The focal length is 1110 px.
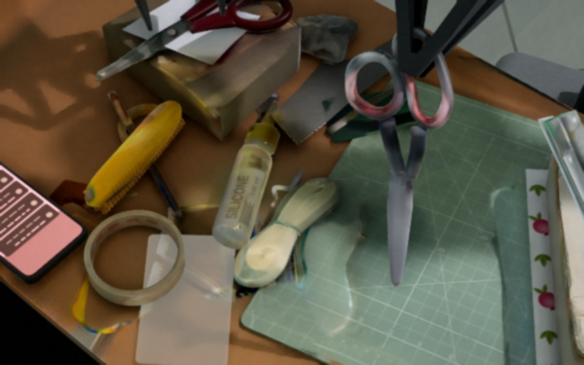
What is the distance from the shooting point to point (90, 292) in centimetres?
90.5

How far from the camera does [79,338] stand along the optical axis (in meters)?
0.878

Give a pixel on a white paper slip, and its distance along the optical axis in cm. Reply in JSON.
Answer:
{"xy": [221, 40], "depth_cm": 101.0}

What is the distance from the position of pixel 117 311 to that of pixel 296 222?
0.536 feet

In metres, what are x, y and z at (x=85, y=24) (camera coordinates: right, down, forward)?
(-0.206, -0.158, 1.101)

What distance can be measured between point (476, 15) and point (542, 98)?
0.313 meters

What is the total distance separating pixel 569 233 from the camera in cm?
84.8

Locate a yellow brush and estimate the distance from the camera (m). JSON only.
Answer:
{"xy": [123, 169], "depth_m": 0.939}

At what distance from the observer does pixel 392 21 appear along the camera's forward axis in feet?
3.562

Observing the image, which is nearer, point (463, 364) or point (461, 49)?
point (463, 364)

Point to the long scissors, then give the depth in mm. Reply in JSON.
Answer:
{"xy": [213, 22], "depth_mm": 1026}

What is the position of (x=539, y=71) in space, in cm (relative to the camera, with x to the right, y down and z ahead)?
(39.1, -17.5, 174.2)

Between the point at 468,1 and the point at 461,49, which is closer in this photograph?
the point at 468,1

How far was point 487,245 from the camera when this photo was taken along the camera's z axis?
35.95 inches

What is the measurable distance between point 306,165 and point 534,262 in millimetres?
216

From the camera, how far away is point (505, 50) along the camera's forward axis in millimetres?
2058

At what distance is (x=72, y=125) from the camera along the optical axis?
3.342ft

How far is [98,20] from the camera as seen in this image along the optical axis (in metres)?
1.104

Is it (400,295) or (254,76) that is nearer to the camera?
(400,295)

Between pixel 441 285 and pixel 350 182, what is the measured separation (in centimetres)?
12.7
